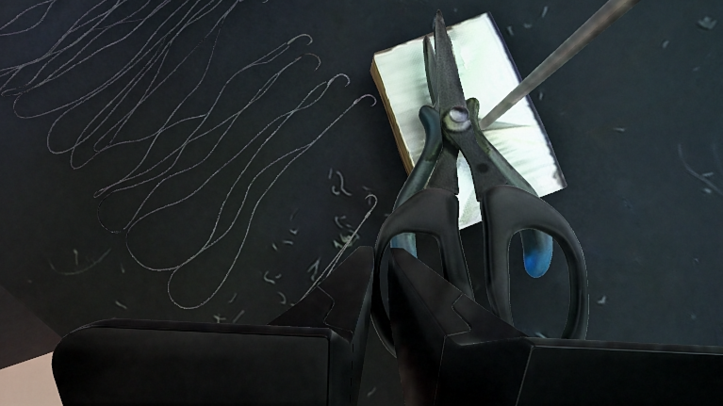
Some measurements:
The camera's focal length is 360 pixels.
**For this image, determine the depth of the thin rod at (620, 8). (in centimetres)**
8.4

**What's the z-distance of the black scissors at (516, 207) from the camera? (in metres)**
0.106

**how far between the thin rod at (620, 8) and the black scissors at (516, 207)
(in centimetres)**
5.4

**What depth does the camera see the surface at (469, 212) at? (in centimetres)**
17.3

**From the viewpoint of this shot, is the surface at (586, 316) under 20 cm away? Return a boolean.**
True

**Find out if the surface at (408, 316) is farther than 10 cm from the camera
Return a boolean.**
False

